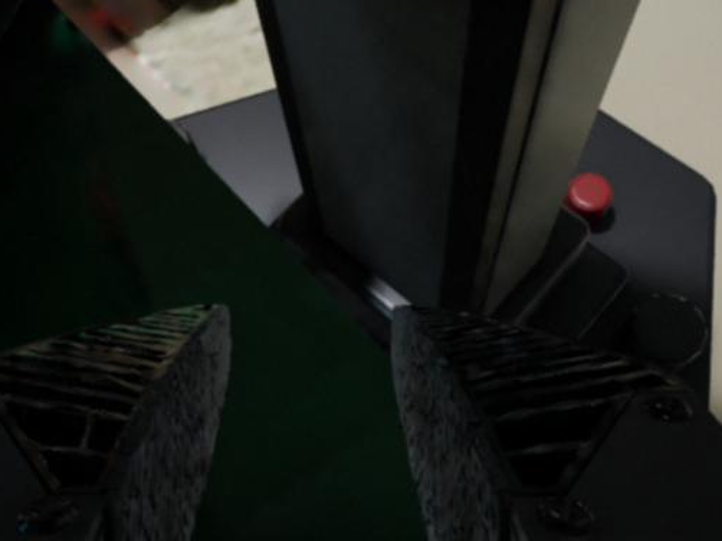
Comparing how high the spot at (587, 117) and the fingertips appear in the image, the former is higher.
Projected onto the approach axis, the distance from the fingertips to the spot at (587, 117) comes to 26.5 centimeters.
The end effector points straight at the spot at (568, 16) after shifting 8.3 centimeters right and 4.8 centimeters up.
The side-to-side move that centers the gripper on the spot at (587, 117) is 13.0 centimeters right.
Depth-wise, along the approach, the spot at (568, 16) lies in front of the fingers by 14.9 centimeters.
